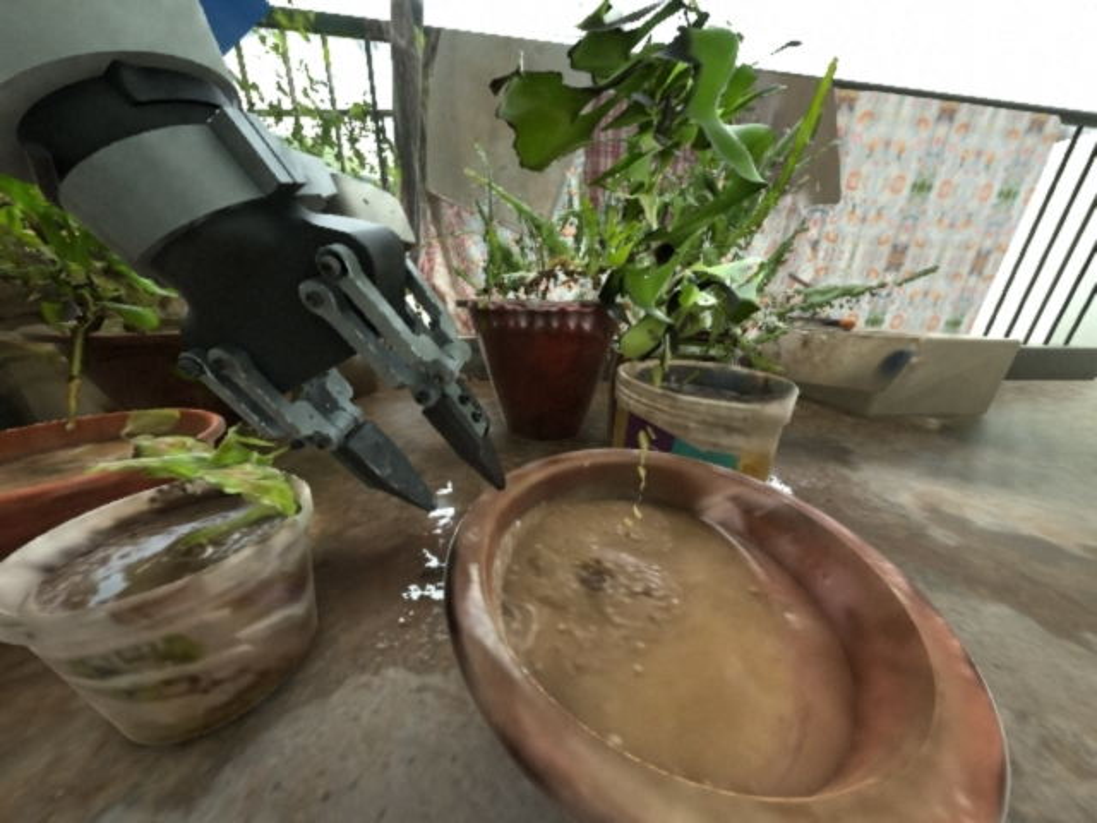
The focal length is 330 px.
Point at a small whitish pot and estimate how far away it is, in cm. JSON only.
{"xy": [237, 612], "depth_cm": 19.6}
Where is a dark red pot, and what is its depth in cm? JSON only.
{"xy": [569, 357], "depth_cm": 54.8}
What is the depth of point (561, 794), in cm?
8.3
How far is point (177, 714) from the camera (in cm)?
19.4
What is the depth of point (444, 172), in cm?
92.6
